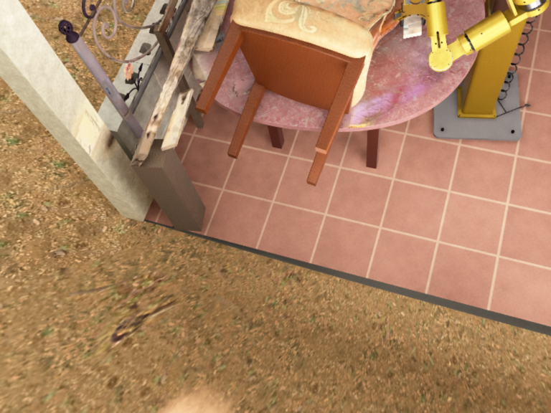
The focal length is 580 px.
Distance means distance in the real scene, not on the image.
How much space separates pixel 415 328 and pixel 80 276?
1695 mm

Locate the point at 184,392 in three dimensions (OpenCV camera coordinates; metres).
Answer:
(-0.431, 0.877, 2.738)

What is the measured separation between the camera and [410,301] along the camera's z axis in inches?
112.90

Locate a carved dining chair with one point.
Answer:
(287, 57)

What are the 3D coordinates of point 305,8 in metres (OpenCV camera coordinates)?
(0.098, -0.648, 1.906)

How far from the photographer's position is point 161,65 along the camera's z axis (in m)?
2.898

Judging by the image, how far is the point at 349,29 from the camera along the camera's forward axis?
1.874 metres

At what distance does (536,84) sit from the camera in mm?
3167

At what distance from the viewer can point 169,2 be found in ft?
8.538

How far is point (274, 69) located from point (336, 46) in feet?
1.072

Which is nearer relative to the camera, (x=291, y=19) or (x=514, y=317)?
(x=291, y=19)

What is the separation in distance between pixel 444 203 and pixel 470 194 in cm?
13.8

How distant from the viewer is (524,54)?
10.695ft

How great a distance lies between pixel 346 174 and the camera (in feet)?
10.084

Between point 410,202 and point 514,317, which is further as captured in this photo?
point 410,202

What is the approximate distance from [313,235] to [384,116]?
0.871 meters

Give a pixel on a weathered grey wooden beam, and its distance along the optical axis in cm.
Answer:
[186,46], 246.7 cm

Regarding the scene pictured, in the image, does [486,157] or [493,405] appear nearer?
[493,405]

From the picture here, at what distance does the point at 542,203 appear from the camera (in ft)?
9.425
